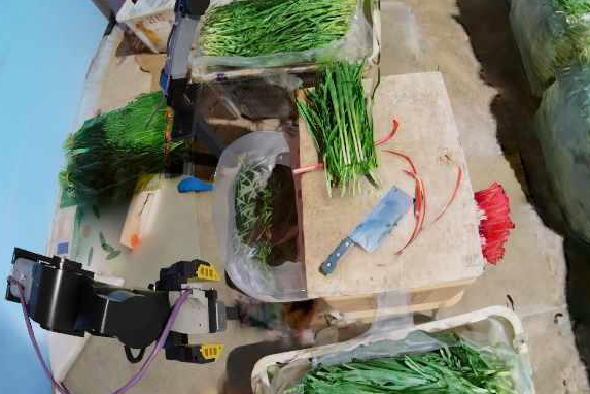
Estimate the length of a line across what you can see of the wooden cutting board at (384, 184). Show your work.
Actual size ≈ 42.5 cm
Edges: (301, 195), (468, 173)
Size in pixels = √((468 - 301)² + (195 - 173)²) = 168 px
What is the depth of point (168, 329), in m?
0.32
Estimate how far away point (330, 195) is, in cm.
84.4
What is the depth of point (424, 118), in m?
0.90
